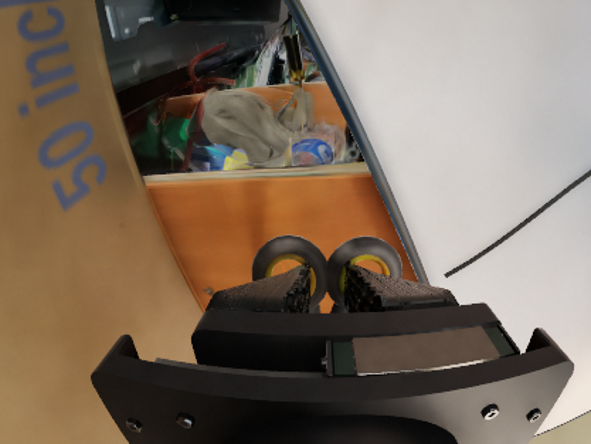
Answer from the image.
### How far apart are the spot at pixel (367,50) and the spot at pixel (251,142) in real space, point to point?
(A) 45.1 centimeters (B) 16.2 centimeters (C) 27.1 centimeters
A

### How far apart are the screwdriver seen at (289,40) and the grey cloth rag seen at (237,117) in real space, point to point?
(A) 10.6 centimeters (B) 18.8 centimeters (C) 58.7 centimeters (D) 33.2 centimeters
B

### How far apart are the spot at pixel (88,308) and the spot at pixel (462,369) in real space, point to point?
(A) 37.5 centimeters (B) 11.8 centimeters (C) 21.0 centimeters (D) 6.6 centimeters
C

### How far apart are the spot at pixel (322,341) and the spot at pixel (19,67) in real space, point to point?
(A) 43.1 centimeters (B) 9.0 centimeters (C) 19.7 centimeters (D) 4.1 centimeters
C

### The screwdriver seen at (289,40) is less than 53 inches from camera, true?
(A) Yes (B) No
A

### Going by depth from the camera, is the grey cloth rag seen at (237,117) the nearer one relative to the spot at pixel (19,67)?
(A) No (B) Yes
A

